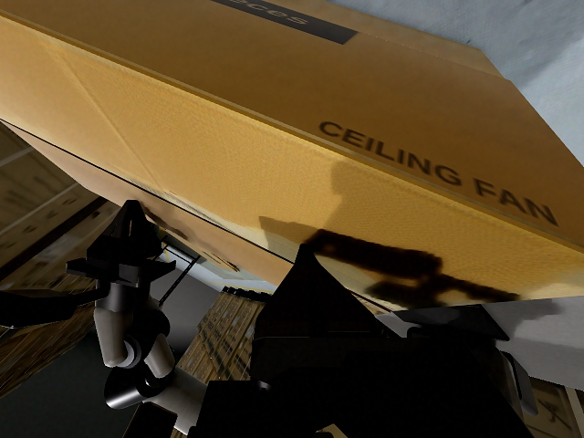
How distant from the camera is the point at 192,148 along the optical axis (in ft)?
0.326

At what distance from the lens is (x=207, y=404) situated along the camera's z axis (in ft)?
0.251

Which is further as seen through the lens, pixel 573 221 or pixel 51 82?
pixel 51 82

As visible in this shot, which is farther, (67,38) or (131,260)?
(131,260)

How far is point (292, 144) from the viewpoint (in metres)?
0.070

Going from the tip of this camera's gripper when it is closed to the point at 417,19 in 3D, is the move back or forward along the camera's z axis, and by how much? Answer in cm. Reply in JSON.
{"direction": "forward", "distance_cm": 9.4}

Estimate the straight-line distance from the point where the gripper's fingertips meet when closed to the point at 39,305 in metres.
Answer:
0.234

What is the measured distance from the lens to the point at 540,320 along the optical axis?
10.57 inches

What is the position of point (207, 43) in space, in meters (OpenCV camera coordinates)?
(-0.048, -0.100, 0.099)

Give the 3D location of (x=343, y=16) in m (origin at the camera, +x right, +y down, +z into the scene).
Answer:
(0.061, -0.239, 0.204)

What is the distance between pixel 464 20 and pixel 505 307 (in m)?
0.416

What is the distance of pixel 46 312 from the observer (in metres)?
0.155

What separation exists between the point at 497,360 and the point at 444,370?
49.8 cm

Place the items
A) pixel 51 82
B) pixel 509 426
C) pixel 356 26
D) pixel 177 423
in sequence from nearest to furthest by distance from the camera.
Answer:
1. pixel 509 426
2. pixel 51 82
3. pixel 356 26
4. pixel 177 423

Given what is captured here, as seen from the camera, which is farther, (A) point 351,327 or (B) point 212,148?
(B) point 212,148

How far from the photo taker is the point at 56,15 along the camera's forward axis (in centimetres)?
8.9

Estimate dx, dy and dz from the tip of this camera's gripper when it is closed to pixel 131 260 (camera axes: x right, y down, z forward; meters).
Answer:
(-0.215, 0.030, 0.086)

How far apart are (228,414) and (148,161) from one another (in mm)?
168

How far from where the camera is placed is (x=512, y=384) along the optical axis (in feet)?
1.057

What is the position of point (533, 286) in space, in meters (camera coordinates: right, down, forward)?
(0.103, 0.029, 0.074)

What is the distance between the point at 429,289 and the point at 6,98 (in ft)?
1.262

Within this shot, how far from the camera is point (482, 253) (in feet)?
0.236

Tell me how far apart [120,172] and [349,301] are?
0.251 metres

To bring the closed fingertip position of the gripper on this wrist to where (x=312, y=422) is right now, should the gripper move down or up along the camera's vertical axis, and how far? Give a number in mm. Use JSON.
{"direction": "down", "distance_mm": 70}

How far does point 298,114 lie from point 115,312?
327mm

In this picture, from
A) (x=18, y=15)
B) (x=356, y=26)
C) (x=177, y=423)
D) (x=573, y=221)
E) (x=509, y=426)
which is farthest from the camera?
(x=177, y=423)

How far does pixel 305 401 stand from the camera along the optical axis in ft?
0.155
